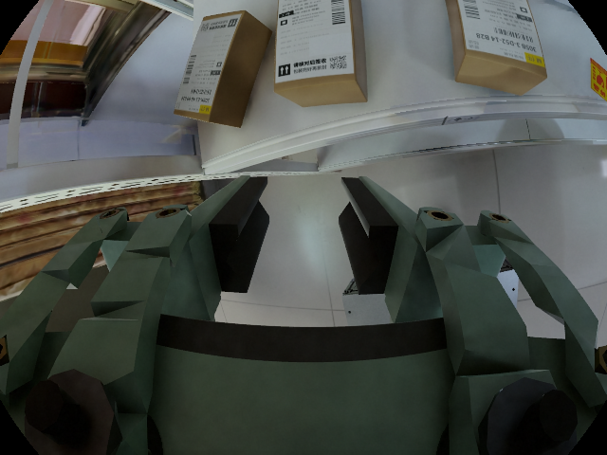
- What is the distance between the camera and the brown box at x=302, y=76, in meters?
- In camera coordinates, the brown box at x=302, y=76 has a depth of 0.183 metres.
- Guess how far the surface at x=278, y=12 is from the lens. [meters]
- The surface at x=278, y=12 is at a depth of 0.175 metres.
- i need the depth for the surface at x=293, y=162
[meters]
- In camera coordinates, the surface at x=293, y=162 has a depth of 0.615 metres.
- which of the surface at x=444, y=49 and the surface at x=230, y=440 does the camera see from farther away
- Between the surface at x=230, y=440 and the surface at x=444, y=49, the one that lies farther from the camera is the surface at x=444, y=49.
- If you measured straight from the surface at x=278, y=12 to the brown box at x=302, y=76 with a ruler, what would you get, in meters?
- The actual distance between the surface at x=278, y=12 and the brown box at x=302, y=76 is close to 0.090 metres.
- Estimate how far from the lens the surface at x=543, y=245 is. [meters]
- Seen from the camera, the surface at x=543, y=245 lies at a depth of 0.652 metres.
- At what distance from the camera does the surface at x=238, y=263 appear, in meters?
- By my estimate, the surface at x=238, y=263 is 0.065 metres from the camera.
